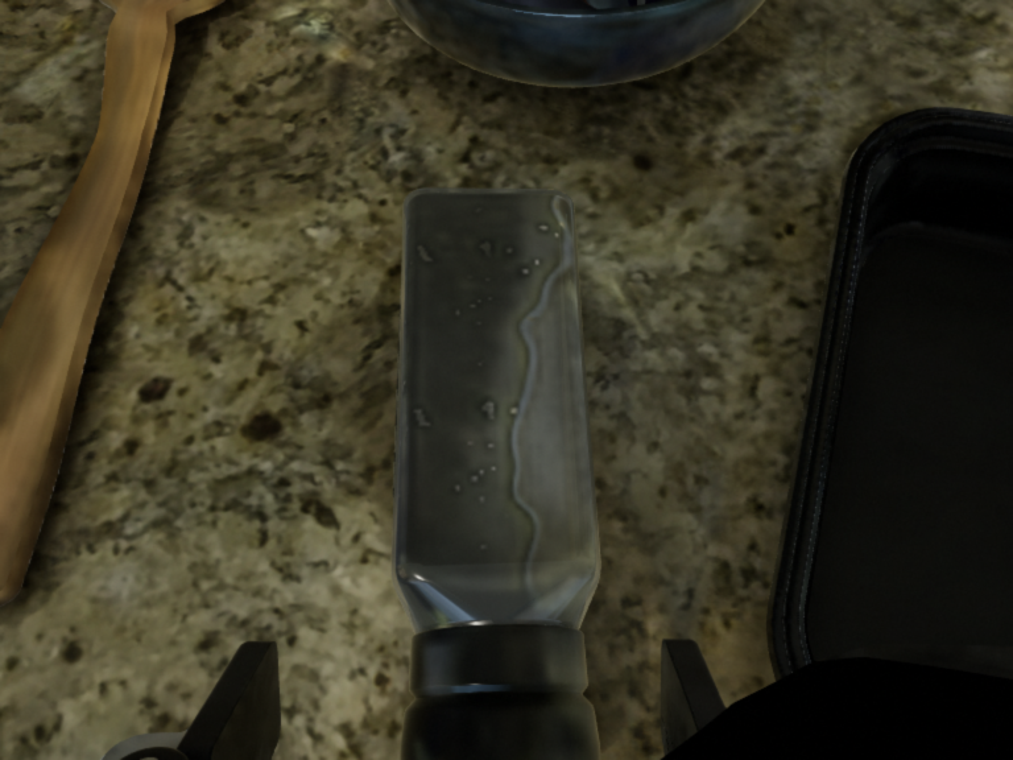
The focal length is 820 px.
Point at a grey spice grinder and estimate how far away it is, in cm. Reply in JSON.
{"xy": [515, 469], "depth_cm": 21.5}
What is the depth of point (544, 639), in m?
0.205
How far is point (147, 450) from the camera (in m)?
0.275
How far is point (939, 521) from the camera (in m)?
0.263
